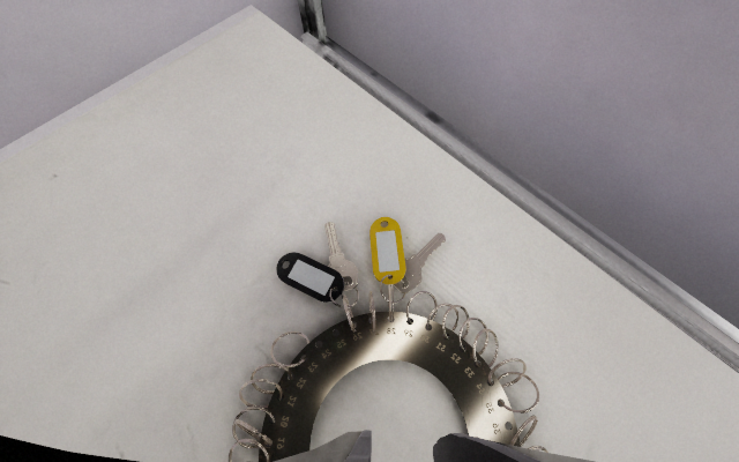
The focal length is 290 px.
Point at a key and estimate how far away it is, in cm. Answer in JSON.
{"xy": [412, 265], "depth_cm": 19.7}
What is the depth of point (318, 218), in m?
0.214
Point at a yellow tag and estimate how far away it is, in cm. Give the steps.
Pixel: (385, 252)
Edge pixels: (372, 252), (402, 249)
Span in the image = sqrt((402 - 372)**2 + (252 - 249)**2) = 30 px
True span ~ 2.1 cm
Distance from the camera = focal length * true span / span in the image = 290 * 2.1 / 30 = 20.3 cm
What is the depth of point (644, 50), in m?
0.164
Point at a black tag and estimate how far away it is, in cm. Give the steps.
Pixel: (310, 283)
Edge pixels: (303, 291), (318, 262)
Span in the image = sqrt((318 - 303)**2 + (291 - 262)**2) = 33 px
True span ~ 2.1 cm
Distance from the camera = focal length * true span / span in the image = 290 * 2.1 / 33 = 18.5 cm
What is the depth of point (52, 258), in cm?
20.3
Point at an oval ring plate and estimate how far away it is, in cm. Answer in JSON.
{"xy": [291, 417], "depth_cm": 16.1}
